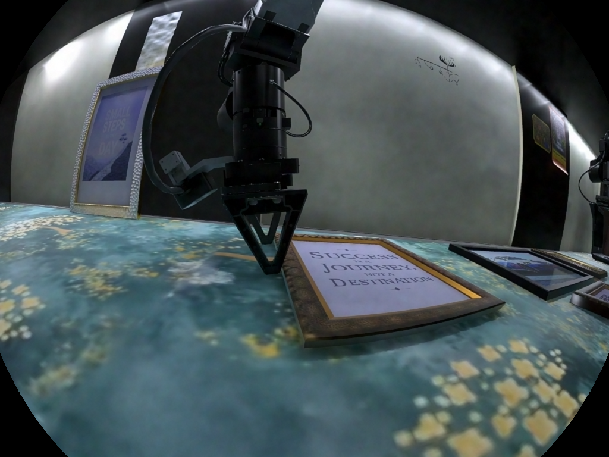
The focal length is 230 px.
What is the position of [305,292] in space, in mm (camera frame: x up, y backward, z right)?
(-44, -152, 1)

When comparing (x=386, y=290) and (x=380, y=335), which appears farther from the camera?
(x=386, y=290)

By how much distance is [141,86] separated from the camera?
0.340m

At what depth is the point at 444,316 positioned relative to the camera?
0.408 ft

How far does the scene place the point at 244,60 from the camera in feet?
0.632

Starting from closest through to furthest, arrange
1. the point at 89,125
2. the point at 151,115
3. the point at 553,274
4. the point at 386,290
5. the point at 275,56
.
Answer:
the point at 151,115
the point at 386,290
the point at 275,56
the point at 553,274
the point at 89,125

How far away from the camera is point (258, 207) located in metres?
0.187

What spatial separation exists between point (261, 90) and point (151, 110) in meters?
0.136

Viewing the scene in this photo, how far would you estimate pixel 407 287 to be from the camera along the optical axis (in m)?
0.188

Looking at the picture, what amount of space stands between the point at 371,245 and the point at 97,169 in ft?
1.902

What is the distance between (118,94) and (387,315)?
64.4 cm

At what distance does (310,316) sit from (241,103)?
19.9 centimetres

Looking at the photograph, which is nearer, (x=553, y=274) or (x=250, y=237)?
(x=250, y=237)

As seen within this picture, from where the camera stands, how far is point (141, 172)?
345mm

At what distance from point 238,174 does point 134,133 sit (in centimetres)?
36.9

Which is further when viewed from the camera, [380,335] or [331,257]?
[331,257]

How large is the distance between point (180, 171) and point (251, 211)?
9.3 cm

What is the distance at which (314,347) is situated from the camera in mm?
110

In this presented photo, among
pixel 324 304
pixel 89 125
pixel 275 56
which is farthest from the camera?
pixel 89 125

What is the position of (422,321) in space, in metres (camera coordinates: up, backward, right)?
(-0.058, -0.120, 0.074)

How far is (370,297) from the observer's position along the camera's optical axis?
16.6cm

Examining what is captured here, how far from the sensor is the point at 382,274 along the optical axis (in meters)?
0.216

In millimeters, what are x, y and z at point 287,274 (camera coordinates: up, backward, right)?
(-37, -181, -14)
